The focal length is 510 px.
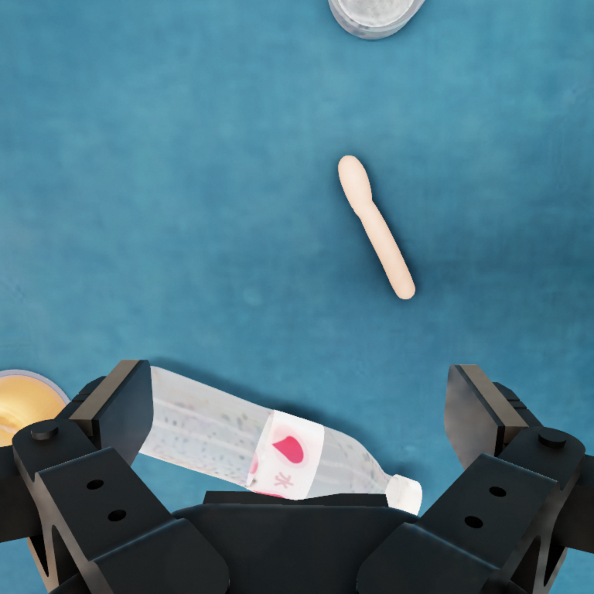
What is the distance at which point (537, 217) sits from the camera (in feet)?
1.177

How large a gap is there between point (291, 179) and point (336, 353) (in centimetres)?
13.5

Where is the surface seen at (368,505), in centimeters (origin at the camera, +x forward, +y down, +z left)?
(8.5, 3.5, -1.2)

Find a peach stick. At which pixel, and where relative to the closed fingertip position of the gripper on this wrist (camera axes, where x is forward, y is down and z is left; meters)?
(357, 175), offset (0.186, -0.107, -0.040)

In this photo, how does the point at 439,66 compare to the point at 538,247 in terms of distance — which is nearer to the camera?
the point at 439,66

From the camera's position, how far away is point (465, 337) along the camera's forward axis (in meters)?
0.384

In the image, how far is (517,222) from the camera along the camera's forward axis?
1.181ft

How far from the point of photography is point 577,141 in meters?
0.344

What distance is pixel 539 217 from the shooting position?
359mm

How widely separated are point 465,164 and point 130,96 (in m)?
0.234

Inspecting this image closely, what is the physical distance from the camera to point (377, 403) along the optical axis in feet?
1.316

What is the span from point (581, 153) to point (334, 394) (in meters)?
0.245

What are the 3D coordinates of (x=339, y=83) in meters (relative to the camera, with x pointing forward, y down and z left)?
(0.340, -0.142, -0.029)

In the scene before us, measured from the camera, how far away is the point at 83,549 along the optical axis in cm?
6.5

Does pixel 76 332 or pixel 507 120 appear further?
pixel 76 332

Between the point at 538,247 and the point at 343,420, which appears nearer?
the point at 538,247

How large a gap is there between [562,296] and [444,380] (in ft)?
0.348

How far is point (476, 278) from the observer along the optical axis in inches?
14.63
